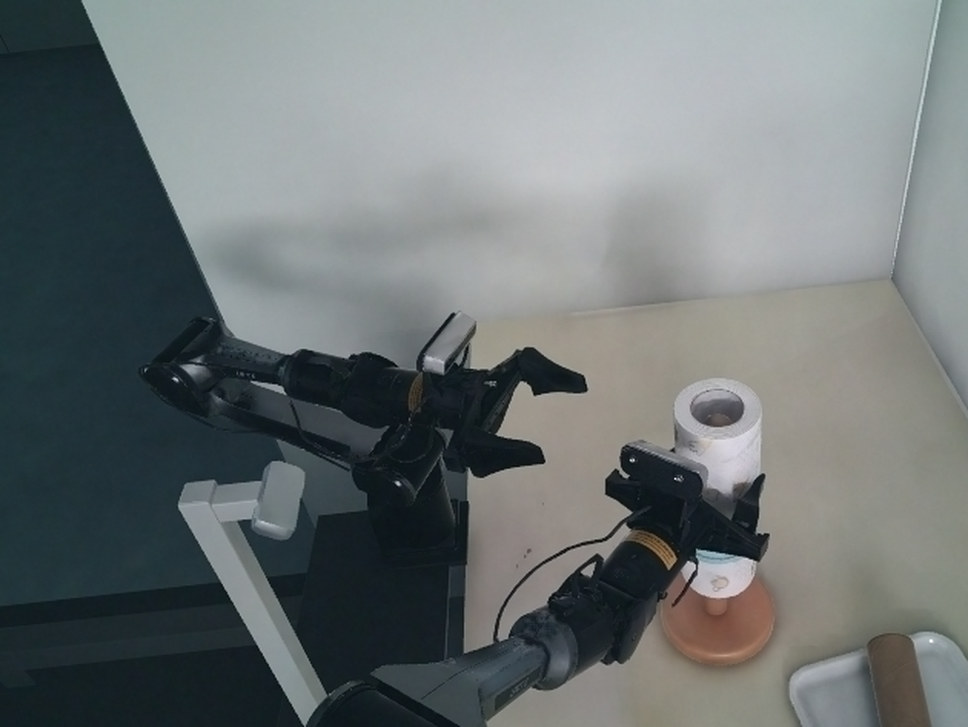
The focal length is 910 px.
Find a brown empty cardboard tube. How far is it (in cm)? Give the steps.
Location: (890, 669)
Endpoints: (874, 691), (923, 682)
Size in pixels = √((923 − 874)² + (691 − 682)²) = 50 px
Physical size ≈ 5.0 cm
Distance = focal length × physical size ÷ size in pixels = 910 × 5.0 ÷ 50 = 91.0 cm
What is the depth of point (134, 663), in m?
1.147
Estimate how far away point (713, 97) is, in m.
1.290
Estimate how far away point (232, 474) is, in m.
2.367
